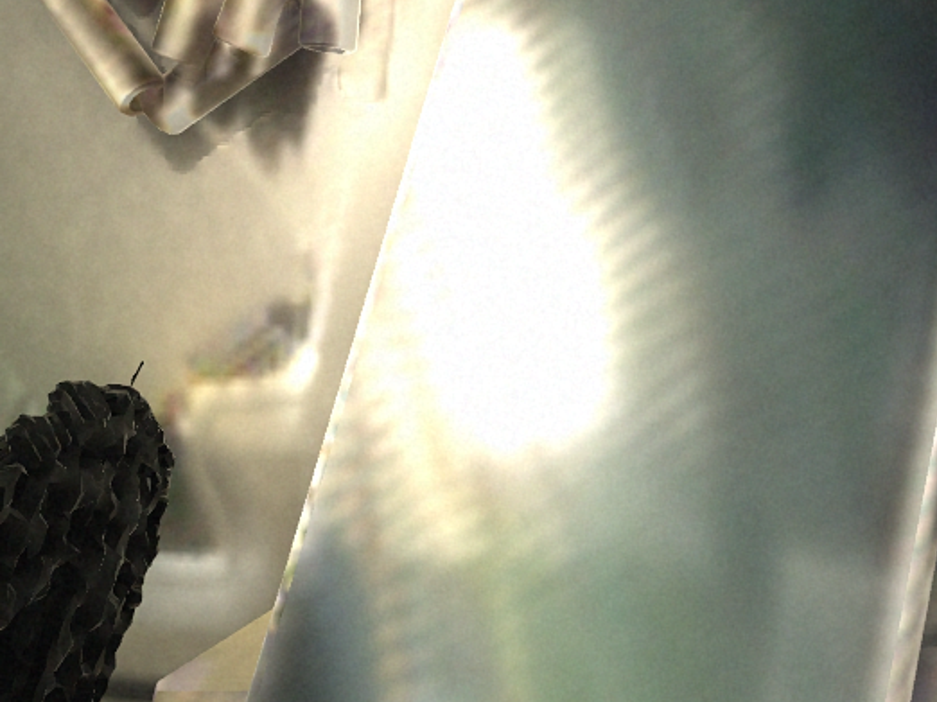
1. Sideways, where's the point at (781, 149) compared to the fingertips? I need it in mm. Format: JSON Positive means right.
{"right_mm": 22}
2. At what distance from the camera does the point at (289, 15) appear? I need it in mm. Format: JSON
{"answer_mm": 146}
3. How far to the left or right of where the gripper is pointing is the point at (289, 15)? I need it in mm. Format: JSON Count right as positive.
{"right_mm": -46}
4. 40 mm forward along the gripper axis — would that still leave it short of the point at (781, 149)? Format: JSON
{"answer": false}
